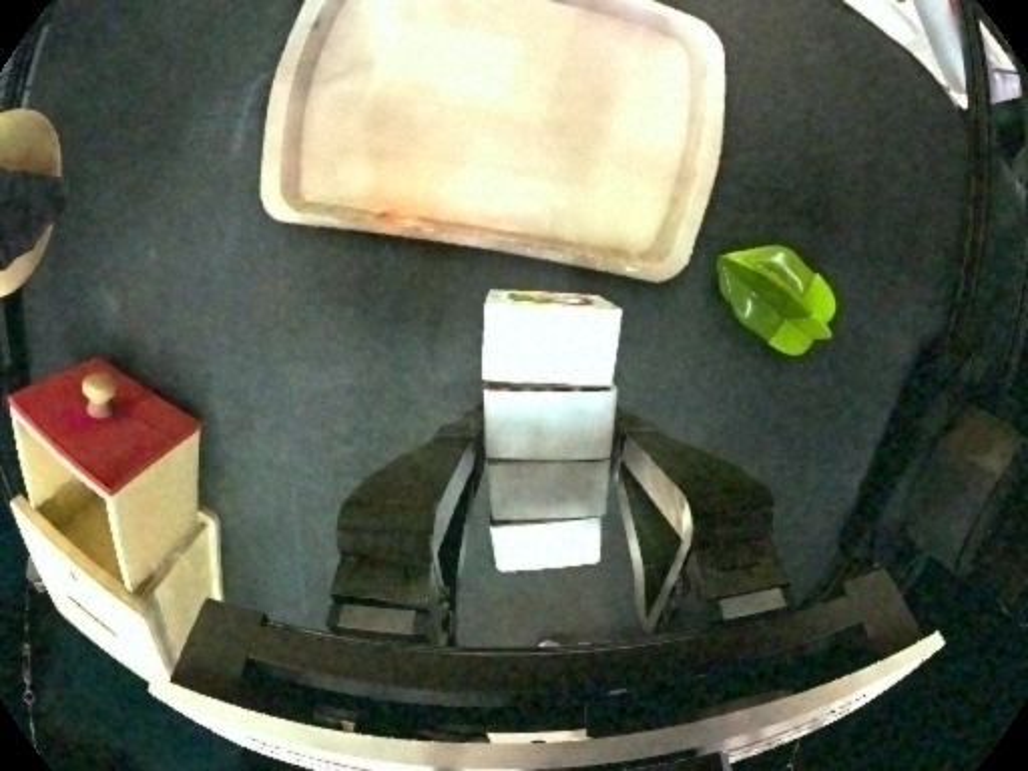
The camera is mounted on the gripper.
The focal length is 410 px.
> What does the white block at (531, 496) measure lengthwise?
0.036 meters
